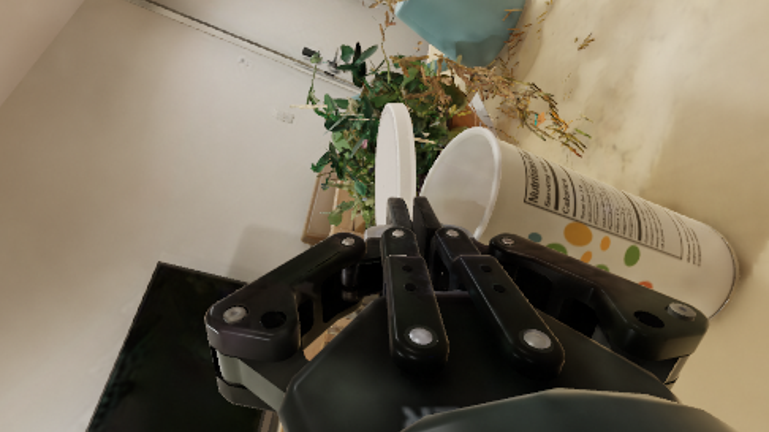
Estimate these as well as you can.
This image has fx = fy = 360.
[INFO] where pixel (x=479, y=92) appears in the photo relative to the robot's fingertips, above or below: above
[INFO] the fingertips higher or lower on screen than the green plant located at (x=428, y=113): lower
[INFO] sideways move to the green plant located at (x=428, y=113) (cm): right: 5.3
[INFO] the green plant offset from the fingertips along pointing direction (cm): 20.8
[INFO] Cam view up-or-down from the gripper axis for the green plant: up
